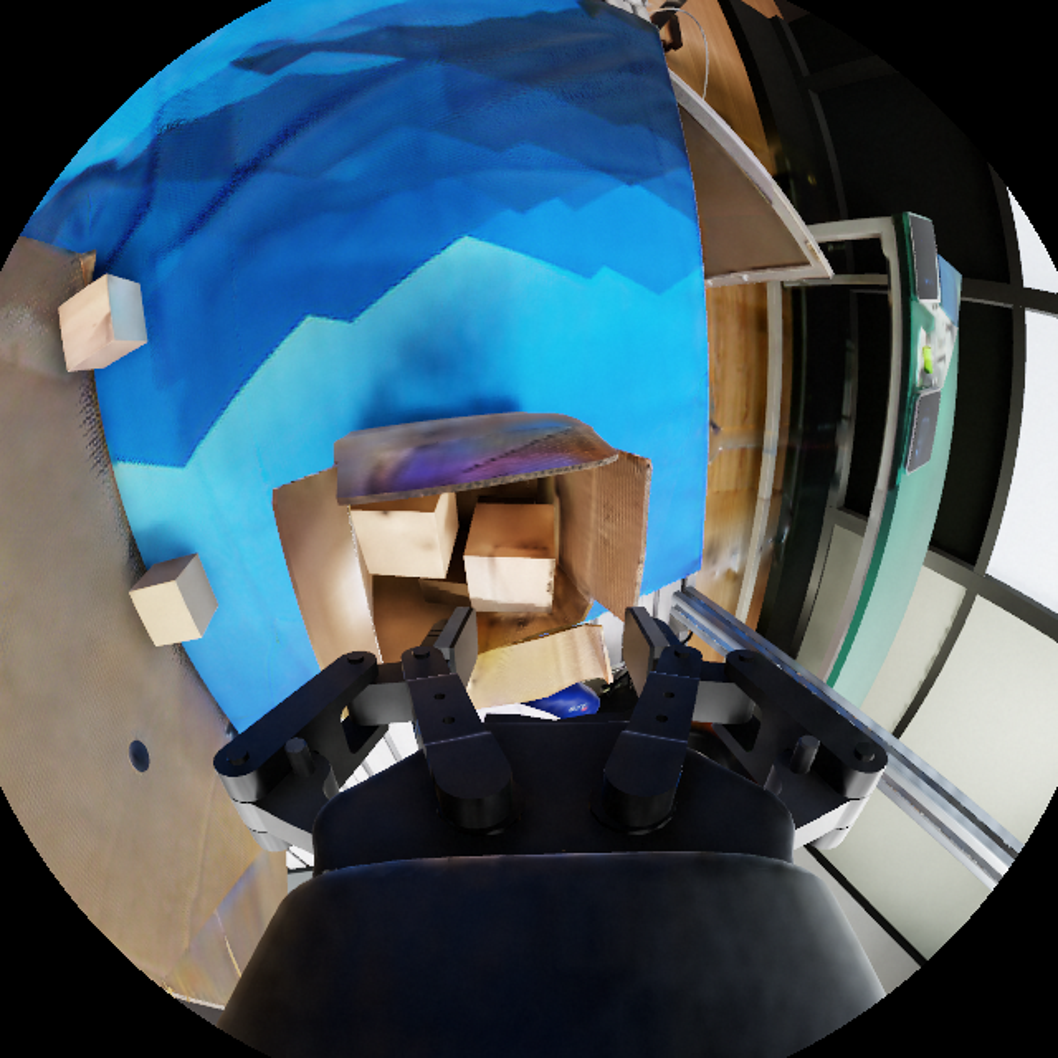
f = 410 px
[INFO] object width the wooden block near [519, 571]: 49 mm.
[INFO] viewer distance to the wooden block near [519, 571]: 219 mm.
